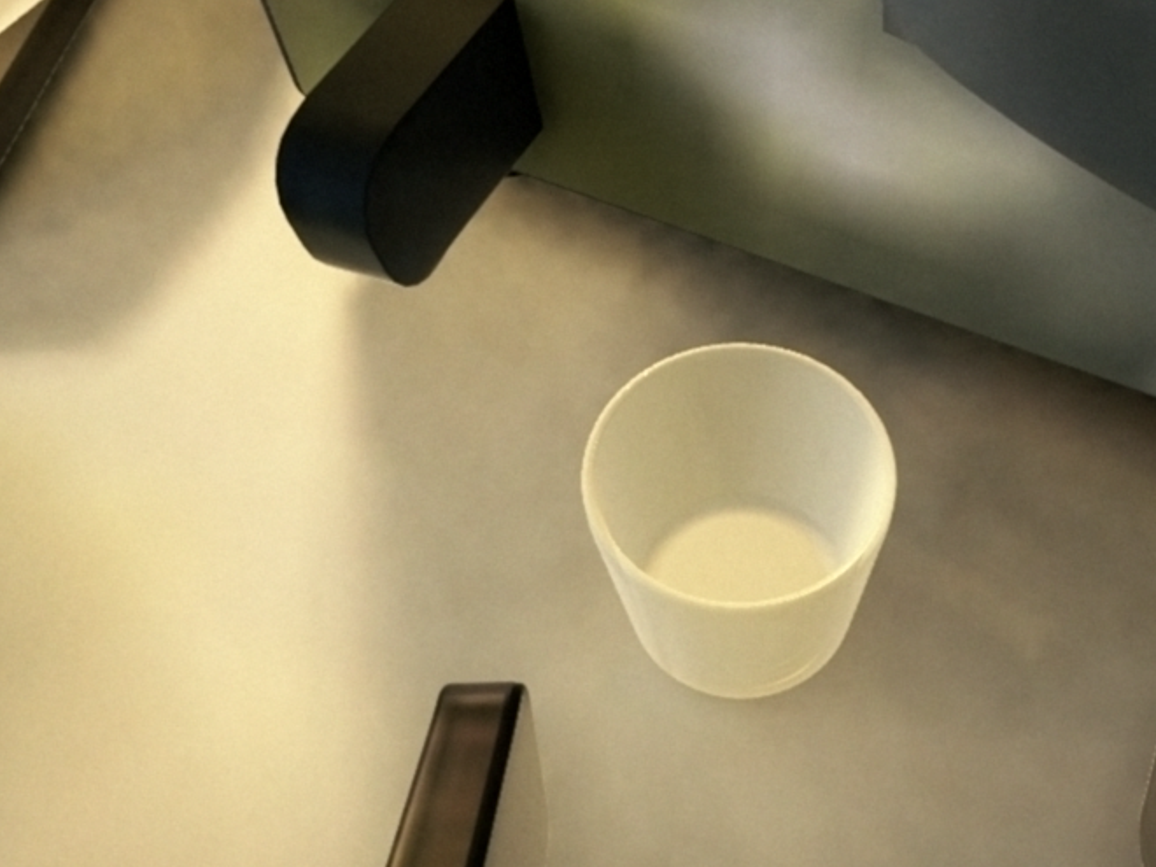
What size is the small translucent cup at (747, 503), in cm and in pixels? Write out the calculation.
True size ≈ 4.7 cm
Edge pixels: (681, 353), (820, 667)
Size in the image = √((820 - 681)² + (667 - 353)²) = 343 px
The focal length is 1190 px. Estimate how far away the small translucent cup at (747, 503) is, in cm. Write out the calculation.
Distance = focal length × true size / size in the image = 1190 × 4.7 / 343 = 16.3 cm
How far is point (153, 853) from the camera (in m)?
0.16
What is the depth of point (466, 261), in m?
0.22
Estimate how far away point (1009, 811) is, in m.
0.16
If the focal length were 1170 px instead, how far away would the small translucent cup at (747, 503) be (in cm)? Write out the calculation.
Distance = focal length × true size / size in the image = 1170 × 4.7 / 343 = 16.0 cm
